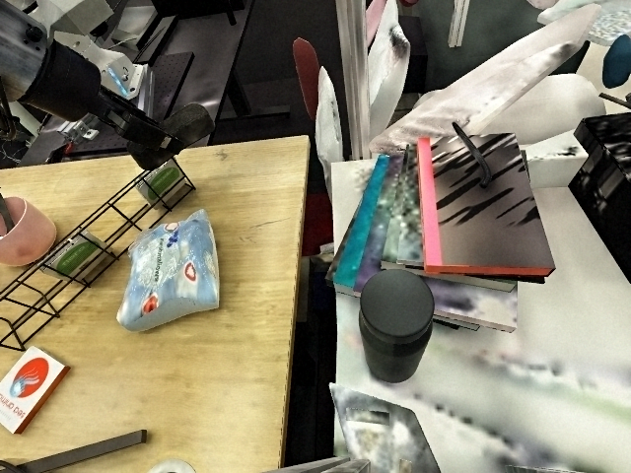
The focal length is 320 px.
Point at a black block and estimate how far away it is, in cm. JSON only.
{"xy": [181, 125], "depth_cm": 46.7}
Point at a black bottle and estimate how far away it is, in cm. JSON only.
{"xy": [396, 333], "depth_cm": 28.8}
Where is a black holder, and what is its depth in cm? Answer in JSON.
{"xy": [79, 233], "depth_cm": 52.5}
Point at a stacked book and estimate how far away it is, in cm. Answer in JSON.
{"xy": [455, 205], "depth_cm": 43.4}
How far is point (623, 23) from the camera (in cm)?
67.6
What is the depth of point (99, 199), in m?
0.731
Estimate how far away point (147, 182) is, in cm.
58.6
